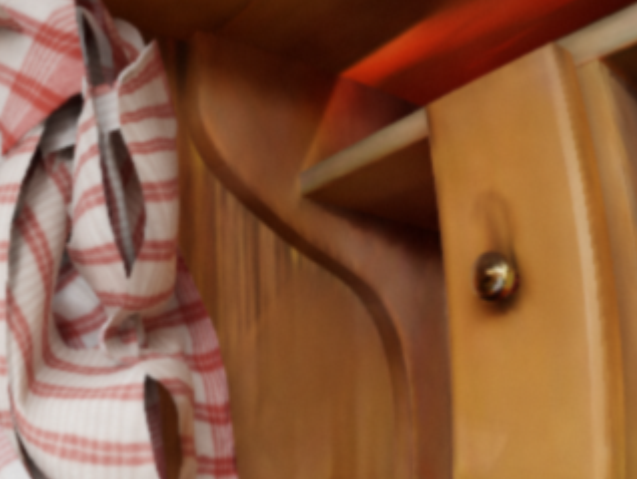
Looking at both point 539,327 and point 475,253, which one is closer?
point 539,327

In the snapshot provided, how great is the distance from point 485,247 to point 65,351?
0.209m

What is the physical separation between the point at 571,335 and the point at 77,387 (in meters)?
0.213

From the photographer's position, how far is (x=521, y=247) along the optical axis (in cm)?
29.2

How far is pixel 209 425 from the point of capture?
343 mm

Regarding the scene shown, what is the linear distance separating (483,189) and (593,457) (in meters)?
0.130

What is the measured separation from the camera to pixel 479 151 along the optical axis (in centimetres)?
31.9

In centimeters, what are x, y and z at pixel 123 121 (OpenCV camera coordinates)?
(-8.7, -5.6, 29.8)

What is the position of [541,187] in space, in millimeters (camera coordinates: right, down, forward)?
(99, -25, 287)

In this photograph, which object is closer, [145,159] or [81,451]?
[81,451]

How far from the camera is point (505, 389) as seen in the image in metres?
0.287

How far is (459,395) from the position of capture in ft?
1.007

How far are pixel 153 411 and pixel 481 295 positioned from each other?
165 millimetres

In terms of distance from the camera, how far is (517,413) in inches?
10.98

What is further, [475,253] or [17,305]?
[475,253]

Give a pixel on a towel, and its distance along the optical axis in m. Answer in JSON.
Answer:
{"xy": [23, 421], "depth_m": 0.253}

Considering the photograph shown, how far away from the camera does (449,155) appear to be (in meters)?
0.334

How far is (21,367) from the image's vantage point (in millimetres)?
260
